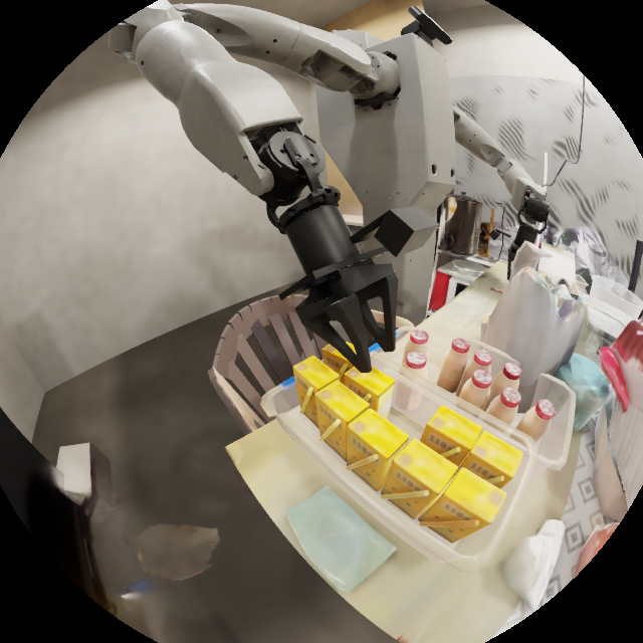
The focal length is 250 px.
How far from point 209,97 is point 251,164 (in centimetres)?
8.9

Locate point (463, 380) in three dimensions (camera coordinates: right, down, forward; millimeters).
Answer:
(191, 79, 289)

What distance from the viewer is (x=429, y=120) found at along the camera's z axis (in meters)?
0.398

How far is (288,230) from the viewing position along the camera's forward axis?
21.8cm

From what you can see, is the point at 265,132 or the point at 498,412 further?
the point at 265,132

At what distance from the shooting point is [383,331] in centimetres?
83.7

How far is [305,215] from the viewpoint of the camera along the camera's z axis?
0.667ft

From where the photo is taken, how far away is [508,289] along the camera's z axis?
0.942ft

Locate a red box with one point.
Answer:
(437, 288)

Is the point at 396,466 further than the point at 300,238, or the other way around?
the point at 300,238

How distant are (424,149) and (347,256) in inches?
17.98

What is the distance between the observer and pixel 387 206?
590 millimetres

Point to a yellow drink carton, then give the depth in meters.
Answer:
(426, 470), 0.157 meters

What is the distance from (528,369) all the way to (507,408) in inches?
3.68

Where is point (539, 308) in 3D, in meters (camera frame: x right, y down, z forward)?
(0.274, -0.016, 0.228)

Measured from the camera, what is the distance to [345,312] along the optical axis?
0.188m

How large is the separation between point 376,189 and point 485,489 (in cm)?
66.9

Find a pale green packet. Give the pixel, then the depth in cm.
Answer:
[324,536], 16.2 cm

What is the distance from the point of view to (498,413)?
0.210 meters
